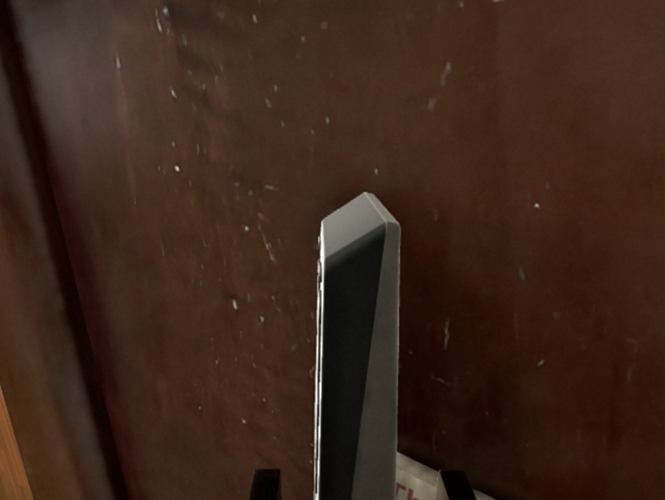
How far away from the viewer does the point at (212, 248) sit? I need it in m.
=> 0.164 m
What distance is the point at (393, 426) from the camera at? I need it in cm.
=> 10.0 cm
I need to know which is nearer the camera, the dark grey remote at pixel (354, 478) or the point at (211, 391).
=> The dark grey remote at pixel (354, 478)
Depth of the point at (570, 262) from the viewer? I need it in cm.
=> 11.5 cm
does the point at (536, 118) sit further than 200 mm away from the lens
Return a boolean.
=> False
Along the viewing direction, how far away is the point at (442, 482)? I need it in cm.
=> 11.6 cm
